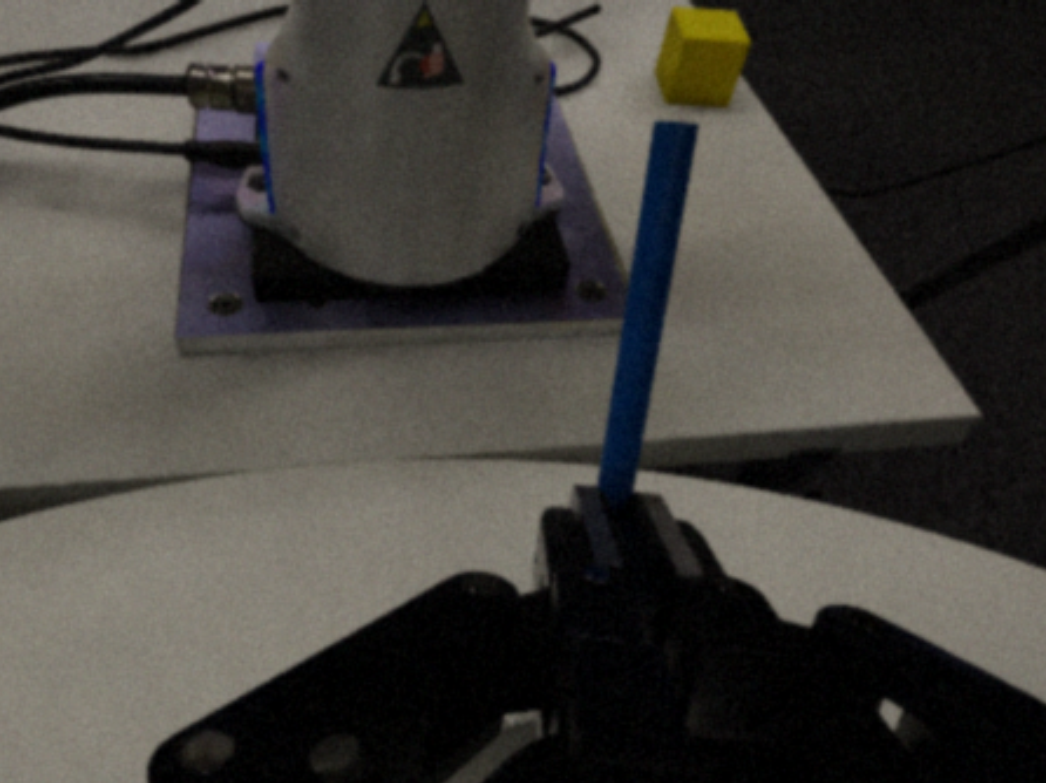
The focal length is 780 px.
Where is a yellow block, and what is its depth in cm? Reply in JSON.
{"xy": [709, 71], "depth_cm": 58.2}
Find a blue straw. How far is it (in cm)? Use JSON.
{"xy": [662, 162], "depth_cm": 13.5}
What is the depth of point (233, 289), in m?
0.422
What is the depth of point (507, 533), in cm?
35.3
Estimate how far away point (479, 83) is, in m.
0.348
